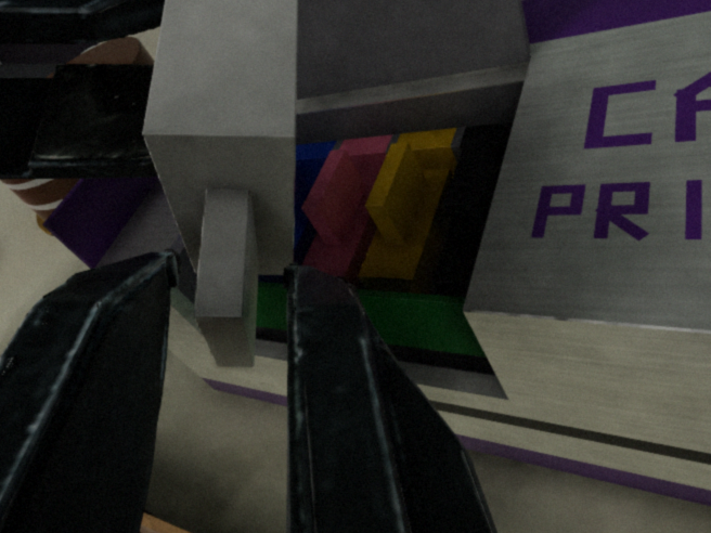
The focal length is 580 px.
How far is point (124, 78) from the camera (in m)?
0.133
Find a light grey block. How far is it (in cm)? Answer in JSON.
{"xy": [214, 172], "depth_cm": 7.5}
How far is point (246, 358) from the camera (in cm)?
8.7
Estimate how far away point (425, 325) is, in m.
0.147
